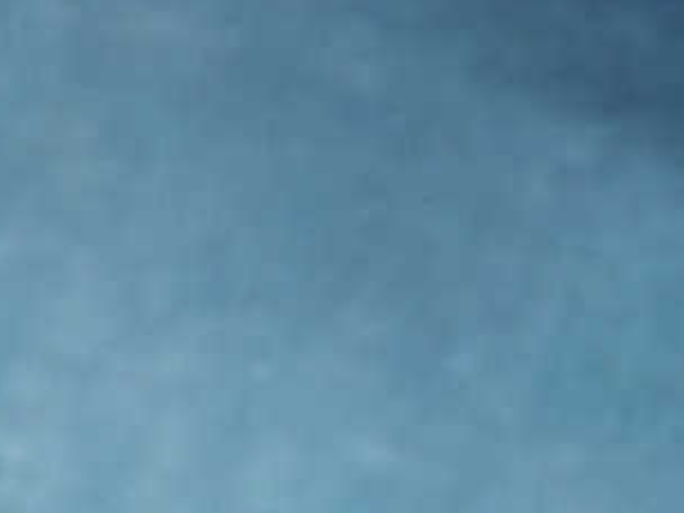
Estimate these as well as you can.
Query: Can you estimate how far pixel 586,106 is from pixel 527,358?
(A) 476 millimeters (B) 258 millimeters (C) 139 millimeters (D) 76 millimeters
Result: D
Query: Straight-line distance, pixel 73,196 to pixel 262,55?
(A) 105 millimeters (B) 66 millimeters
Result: B
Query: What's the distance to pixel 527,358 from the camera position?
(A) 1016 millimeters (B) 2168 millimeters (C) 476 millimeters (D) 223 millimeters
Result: C
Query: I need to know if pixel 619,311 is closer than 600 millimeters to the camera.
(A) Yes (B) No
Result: A
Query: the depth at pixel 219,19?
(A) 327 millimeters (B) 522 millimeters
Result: B
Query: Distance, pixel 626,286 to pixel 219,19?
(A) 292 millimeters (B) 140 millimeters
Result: B
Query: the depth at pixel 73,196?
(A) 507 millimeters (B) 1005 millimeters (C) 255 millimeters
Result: A
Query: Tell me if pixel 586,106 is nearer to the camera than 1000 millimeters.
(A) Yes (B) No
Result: A
